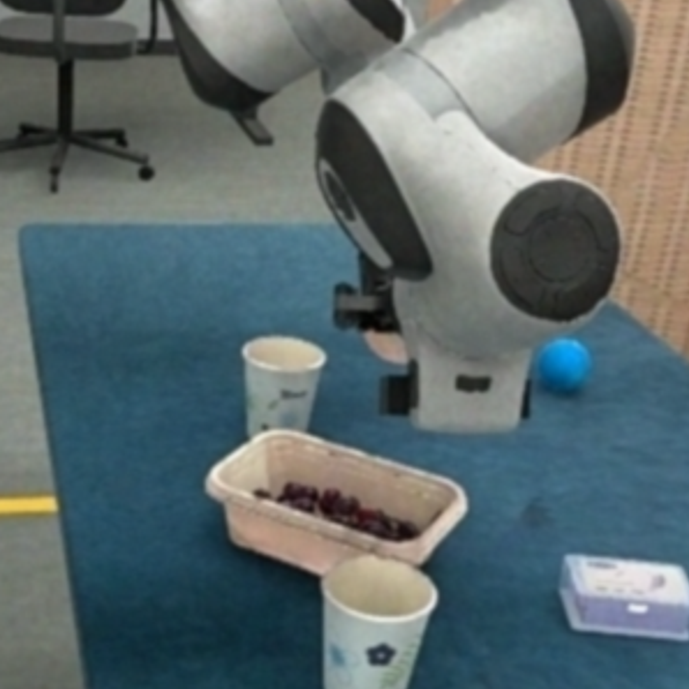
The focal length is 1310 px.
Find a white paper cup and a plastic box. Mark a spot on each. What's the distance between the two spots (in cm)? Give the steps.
White paper cup: at (382, 657), depth ≈ 82.5 cm
Plastic box: at (643, 611), depth ≈ 93.5 cm
Gap across the image ≈ 20.4 cm
Depth gap = 93.5 - 82.5 = 11.0 cm
Distance = √(gap across the image² + depth gap²) = √(20.4² + 11.0²) = 23.2 cm
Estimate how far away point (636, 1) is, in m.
1.794
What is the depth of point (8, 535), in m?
2.453
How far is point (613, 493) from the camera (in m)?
1.139
